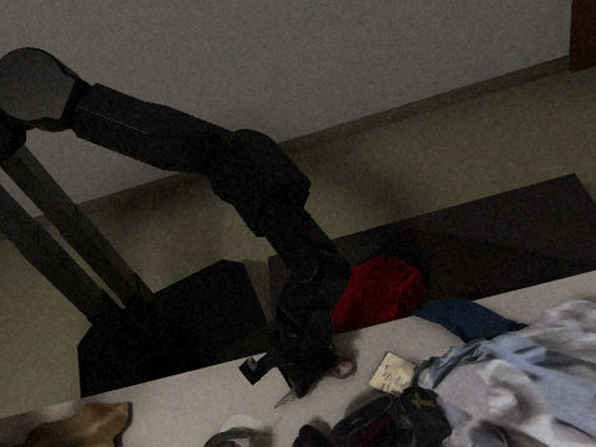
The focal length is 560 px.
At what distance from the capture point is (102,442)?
0.923m

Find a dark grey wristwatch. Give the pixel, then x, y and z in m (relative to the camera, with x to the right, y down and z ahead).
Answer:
[209,443], at (-0.140, 0.348, 0.881)

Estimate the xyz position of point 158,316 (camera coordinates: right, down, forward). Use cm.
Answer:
(-36.7, 24.3, 146.9)

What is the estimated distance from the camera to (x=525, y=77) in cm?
238.6

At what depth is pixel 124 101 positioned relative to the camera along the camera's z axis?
0.926 m

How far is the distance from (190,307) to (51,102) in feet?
3.331

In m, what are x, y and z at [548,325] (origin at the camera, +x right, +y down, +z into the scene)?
(0.328, 0.134, 0.731)

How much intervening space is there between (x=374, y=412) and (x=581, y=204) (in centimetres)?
96.1

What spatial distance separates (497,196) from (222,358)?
850 millimetres

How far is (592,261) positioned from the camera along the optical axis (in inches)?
51.85

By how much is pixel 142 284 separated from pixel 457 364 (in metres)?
0.948

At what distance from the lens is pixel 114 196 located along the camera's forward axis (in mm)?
2648

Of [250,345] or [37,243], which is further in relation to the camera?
[250,345]

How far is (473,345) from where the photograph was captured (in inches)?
30.18

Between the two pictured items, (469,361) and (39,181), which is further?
(39,181)

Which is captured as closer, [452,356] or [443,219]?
[452,356]

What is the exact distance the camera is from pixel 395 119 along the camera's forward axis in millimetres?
2480

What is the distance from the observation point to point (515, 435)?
679mm
